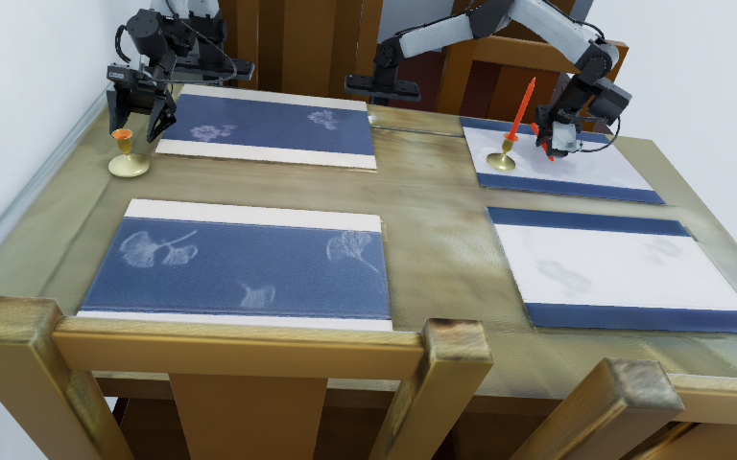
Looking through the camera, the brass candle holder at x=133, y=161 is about 89.9 centimeters away.
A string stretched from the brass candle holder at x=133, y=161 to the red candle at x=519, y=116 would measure 79.1 centimeters.
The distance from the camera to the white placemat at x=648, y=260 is 93.1 centimeters.
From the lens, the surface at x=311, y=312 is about 71.8 centimeters away.
